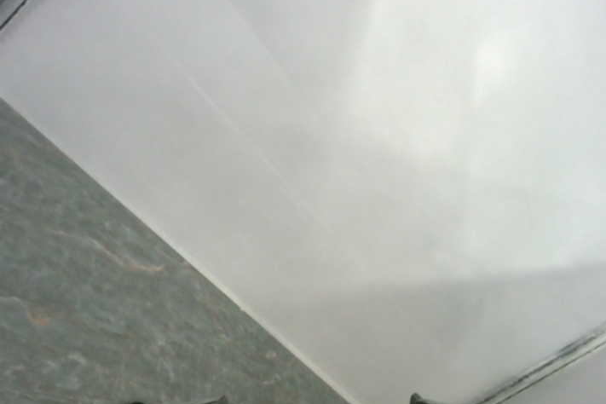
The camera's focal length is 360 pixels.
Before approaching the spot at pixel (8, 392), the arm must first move 0.281 metres left and 0.181 metres down.
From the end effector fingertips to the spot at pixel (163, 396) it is 0.448 metres.
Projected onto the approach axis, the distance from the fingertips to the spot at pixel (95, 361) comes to 0.259 metres.
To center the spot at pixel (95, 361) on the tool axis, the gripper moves 0.257 metres left and 0.214 metres down.
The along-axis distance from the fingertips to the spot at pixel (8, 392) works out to 0.182 metres.
